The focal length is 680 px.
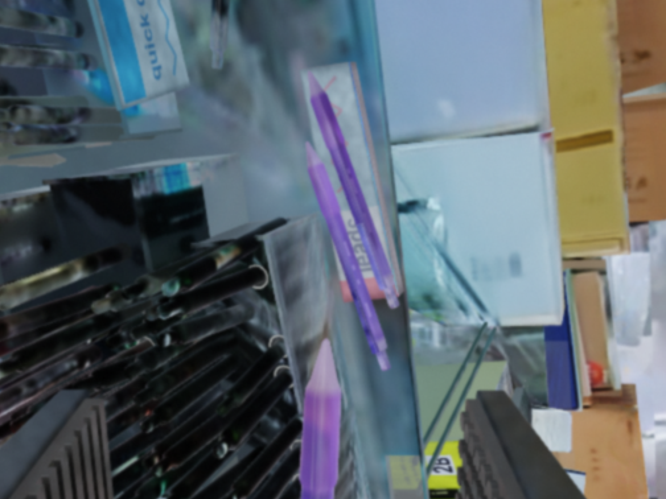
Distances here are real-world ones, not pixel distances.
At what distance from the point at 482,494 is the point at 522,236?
608 mm

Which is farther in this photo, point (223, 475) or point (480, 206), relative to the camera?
point (480, 206)

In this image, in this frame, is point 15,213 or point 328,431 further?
point 15,213

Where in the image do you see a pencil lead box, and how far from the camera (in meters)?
[354,133], 0.396 meters

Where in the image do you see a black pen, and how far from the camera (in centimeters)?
[270,392], 35.1 centimeters

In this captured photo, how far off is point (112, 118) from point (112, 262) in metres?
0.10

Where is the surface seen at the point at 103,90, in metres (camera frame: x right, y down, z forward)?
(-0.134, -0.093, 0.404)

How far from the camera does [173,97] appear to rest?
0.44 m

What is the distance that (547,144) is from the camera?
65.6cm

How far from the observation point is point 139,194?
0.34 metres

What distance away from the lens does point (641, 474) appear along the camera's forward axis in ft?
3.32

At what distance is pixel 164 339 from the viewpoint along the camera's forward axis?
30.1 cm

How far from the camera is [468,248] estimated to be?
70.5 centimetres

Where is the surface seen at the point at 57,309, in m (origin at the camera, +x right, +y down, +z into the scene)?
(-0.130, 0.028, 0.321)

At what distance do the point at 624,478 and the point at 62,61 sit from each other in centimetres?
98.4

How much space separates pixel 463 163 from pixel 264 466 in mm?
438

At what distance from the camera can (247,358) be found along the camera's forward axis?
0.39m

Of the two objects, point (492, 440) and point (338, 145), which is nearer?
point (492, 440)

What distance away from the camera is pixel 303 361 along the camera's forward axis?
0.39m
